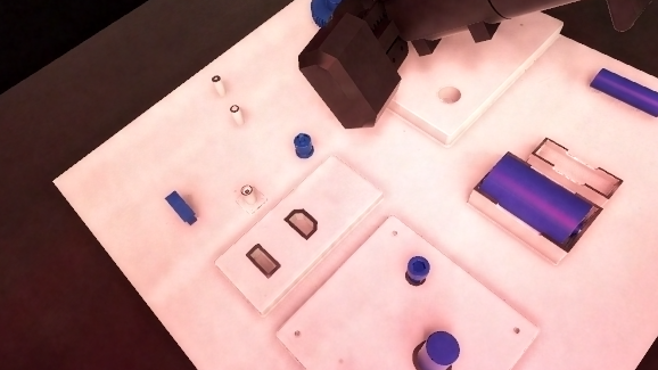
how much farther is the point at 591,48 compared to the large blue cylinder at 512,181
I need it in m. A rough figure will do.
Estimated 0.10 m.
how much farther is the point at 140,154 compared to the point at 311,297
I need it in m. A rough figure will do.
Estimated 0.08 m.
how much farther is the point at 290,83 compared to the point at 504,305
I need it in m. A rough figure will do.
Estimated 0.11 m.
is the point at 616,303 further away than 0.2 m from cam
Write 1 for yes and 0 for no.
1
Work out how far the point at 598,225 is from the camera's viewpoint. I need it in m. A rough figure will do.
I'd estimate 0.29 m.
Estimate the distance that separates the large blue cylinder at 512,181 and the point at 290,83. I need it in m. A rough figure will do.
Somewhere around 0.20 m.
Between the point at 504,305 and the point at 591,48, what's the distance? I need it in m. A rough figure will do.
The distance is about 0.25 m.
